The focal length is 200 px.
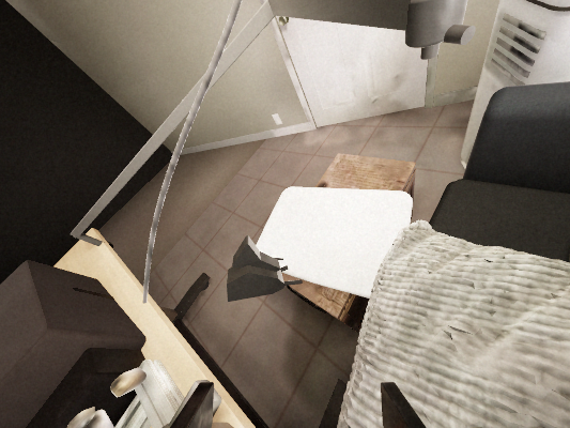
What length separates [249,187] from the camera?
195.5cm

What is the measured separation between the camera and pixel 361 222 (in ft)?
2.475

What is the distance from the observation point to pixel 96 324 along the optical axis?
0.436 metres

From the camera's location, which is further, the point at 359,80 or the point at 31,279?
the point at 359,80

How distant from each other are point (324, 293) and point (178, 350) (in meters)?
0.432

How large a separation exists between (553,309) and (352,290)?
1.544ft

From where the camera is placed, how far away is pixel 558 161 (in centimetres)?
47.9

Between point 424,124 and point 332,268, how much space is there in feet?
4.611

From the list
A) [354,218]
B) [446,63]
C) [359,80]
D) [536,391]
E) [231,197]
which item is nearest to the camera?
[536,391]

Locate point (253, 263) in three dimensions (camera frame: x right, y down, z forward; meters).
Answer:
(-0.062, 0.104, 0.423)

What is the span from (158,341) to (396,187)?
2.877 ft

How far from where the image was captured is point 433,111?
4.764 ft

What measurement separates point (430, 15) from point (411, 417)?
19.5 cm

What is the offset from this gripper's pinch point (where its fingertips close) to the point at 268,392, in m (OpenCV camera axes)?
(-0.077, 0.739, 0.835)

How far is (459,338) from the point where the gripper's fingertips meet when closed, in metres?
0.215

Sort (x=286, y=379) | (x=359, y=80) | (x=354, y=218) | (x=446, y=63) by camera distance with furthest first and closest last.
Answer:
(x=359, y=80), (x=446, y=63), (x=286, y=379), (x=354, y=218)

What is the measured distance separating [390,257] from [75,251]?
128.7cm

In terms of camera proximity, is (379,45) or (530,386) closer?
(530,386)

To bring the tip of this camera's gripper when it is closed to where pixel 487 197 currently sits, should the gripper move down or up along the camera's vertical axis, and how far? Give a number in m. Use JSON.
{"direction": "up", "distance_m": 0.148}

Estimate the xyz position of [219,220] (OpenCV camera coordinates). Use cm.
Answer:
(-58.6, 6.4, 187.1)

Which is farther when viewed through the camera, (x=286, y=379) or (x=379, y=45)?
(x=379, y=45)

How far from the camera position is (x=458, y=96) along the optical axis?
4.488 ft

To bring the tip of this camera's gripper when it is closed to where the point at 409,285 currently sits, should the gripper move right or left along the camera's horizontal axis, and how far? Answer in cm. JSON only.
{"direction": "right", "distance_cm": 17.6}

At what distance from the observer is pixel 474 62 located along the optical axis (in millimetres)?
1204

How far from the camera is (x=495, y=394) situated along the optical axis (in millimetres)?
175

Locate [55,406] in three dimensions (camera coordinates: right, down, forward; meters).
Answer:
(-0.375, 0.315, 0.350)

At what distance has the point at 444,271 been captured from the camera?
0.270 m
